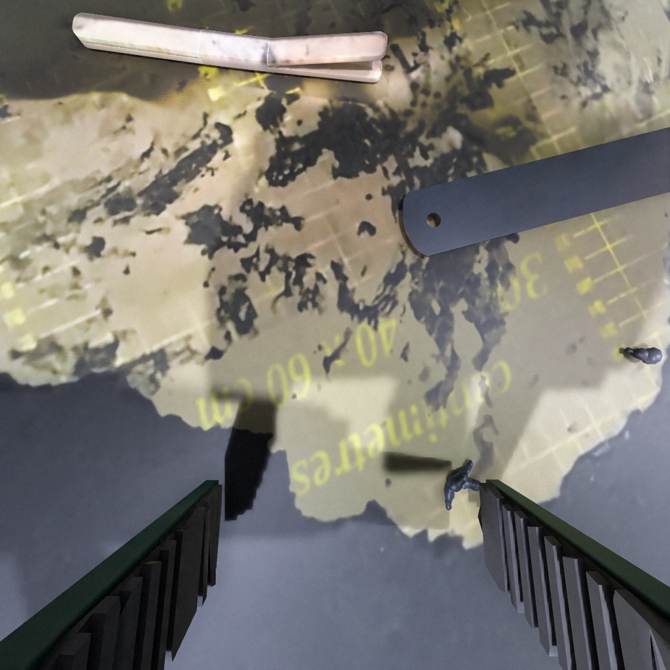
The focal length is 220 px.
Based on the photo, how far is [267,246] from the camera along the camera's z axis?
85 millimetres

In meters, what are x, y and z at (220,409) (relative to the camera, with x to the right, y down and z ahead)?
(-0.042, 0.027, 0.081)

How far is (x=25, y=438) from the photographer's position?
7.8cm

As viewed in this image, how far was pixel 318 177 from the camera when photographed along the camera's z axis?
8.7 centimetres

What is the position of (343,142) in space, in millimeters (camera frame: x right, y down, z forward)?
(3, -76, 88)

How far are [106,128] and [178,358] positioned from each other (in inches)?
3.60

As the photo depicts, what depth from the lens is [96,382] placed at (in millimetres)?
80

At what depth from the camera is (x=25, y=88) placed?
8.4cm

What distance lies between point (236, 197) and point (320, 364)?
0.233 feet

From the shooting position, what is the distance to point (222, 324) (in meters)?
0.083

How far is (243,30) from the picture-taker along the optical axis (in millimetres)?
89

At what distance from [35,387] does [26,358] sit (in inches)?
0.42

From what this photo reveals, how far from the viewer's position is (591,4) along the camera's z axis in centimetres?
9.6

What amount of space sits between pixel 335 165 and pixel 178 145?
0.198 ft
